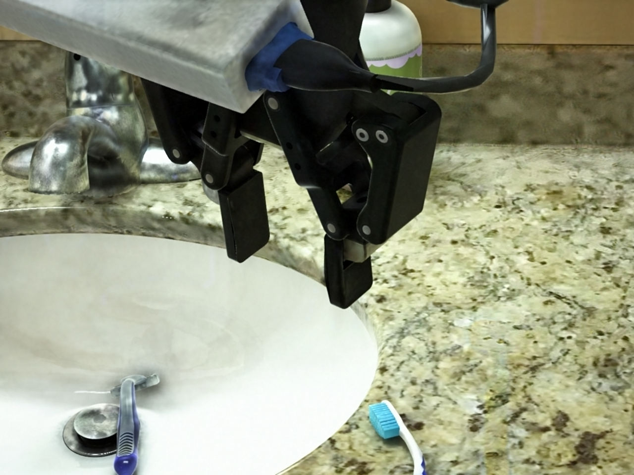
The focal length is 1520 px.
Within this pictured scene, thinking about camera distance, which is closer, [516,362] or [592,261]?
[516,362]

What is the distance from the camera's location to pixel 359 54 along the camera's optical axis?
56.5cm

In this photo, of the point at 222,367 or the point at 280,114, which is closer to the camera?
the point at 280,114

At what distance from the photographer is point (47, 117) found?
3.746 ft

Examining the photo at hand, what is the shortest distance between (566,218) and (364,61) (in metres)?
0.474

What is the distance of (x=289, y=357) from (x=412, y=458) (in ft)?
0.857

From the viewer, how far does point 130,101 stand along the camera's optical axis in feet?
3.465

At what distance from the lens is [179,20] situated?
46.8 cm

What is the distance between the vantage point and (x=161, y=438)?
42.25 inches

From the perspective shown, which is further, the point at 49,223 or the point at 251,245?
the point at 49,223

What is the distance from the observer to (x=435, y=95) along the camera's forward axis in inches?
43.23

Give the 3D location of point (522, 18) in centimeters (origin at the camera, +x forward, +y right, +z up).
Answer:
(106.0, 14.4, 15.3)

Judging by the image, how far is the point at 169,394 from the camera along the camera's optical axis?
112.4 cm

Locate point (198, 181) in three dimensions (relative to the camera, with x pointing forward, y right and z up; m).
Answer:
(1.081, -0.084, 0.040)

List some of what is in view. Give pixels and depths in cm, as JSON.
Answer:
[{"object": "toothbrush", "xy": [381, 414], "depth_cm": 80.9}, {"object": "faucet", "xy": [122, 163], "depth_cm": 106.6}, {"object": "drain stopper", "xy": [98, 432], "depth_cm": 106.6}, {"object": "razor", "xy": [126, 446], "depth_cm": 103.9}]

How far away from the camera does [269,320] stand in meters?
1.051

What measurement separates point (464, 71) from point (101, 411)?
356 mm

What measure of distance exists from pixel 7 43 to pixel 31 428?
0.924 feet
